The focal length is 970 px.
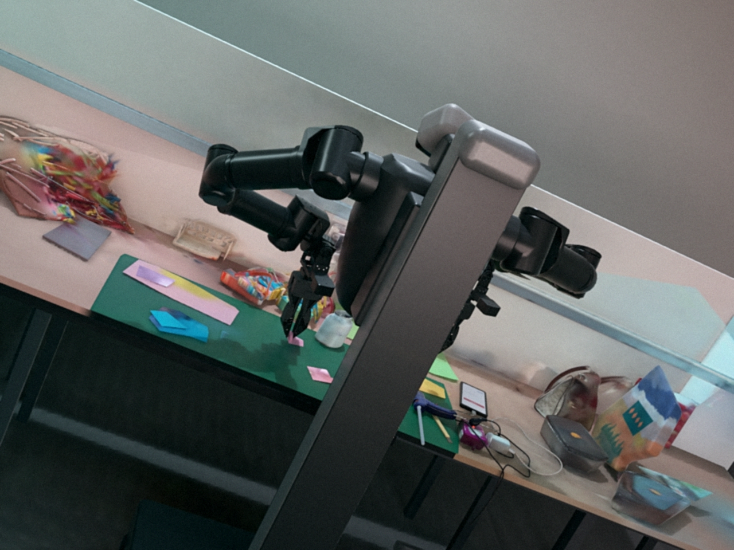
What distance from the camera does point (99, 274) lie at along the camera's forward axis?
92.52 inches

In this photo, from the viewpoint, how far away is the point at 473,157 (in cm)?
173.3

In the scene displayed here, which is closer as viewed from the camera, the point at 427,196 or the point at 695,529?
the point at 427,196

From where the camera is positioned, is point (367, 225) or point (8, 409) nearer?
point (367, 225)

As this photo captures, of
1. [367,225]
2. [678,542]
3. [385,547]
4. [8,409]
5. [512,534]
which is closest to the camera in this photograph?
[367,225]

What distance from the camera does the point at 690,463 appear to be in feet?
10.011

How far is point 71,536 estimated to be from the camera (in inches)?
102.54

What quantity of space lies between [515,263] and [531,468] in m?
0.666

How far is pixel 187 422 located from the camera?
134.09 inches

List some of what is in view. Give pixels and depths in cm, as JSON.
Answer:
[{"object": "colorful shopping bag", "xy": [615, 429], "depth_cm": 272.3}, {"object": "grey case", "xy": [569, 451], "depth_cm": 254.9}, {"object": "white cup", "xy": [342, 327], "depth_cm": 256.6}, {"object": "handbag", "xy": [582, 406], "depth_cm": 283.2}]

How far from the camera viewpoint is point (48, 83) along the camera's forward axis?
2.632m

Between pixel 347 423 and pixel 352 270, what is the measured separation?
31.3 centimetres

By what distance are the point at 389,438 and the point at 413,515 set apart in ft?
5.368

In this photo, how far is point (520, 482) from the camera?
2.381 metres

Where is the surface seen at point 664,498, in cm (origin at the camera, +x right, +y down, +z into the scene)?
(77.9, 58.7, 254.5)

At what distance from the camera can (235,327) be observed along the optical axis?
7.958 ft

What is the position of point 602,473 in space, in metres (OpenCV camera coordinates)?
(0.643, 0.542, 2.646)

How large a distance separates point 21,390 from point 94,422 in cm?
87.9
